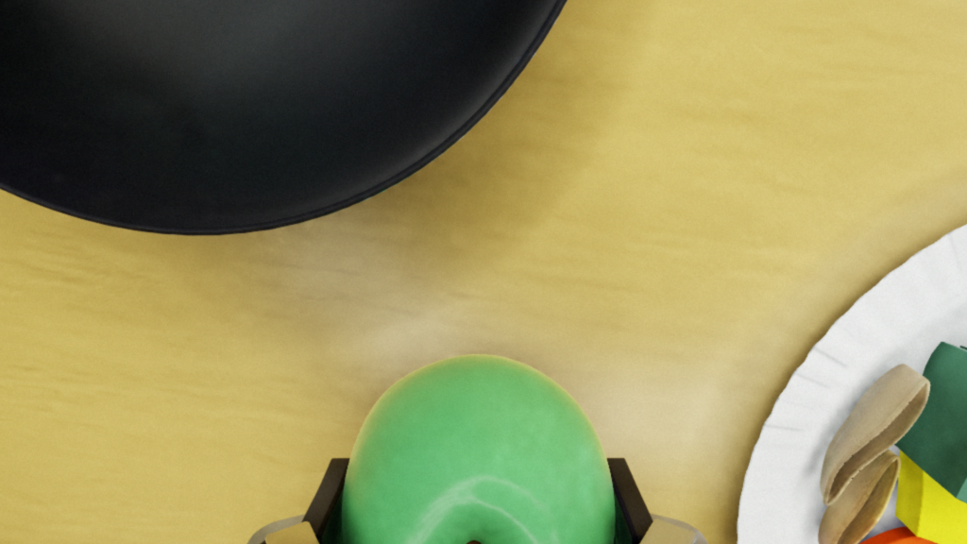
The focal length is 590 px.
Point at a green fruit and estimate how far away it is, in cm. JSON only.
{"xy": [510, 462], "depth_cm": 13.4}
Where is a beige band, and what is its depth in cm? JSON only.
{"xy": [847, 452], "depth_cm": 19.4}
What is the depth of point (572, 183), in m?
0.185
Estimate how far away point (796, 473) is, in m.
0.205
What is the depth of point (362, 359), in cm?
20.5
